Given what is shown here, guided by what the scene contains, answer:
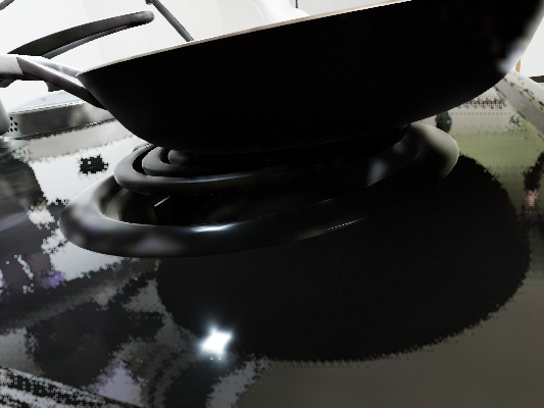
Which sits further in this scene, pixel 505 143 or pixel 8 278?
pixel 505 143

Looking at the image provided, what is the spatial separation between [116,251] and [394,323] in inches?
3.37

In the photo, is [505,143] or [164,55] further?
[505,143]

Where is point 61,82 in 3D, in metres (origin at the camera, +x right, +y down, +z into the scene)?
(-0.097, -0.056, 0.170)

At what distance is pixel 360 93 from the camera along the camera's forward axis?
0.098m

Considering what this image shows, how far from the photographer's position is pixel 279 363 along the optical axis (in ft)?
0.199

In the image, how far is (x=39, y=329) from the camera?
0.084 metres

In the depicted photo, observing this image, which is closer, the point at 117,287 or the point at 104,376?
the point at 104,376

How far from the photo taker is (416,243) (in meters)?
0.086

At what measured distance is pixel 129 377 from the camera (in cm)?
6.5

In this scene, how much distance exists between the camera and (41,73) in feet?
0.572

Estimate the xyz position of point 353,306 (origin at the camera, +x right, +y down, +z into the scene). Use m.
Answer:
(0.016, 0.021, 0.070)

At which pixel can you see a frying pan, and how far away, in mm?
[428, 74], 98 mm

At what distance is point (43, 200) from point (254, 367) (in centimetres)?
17.3

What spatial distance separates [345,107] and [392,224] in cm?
3.6

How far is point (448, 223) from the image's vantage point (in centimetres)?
9.2

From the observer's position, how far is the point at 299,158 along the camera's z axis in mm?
124

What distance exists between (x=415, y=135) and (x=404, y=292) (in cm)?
12.1
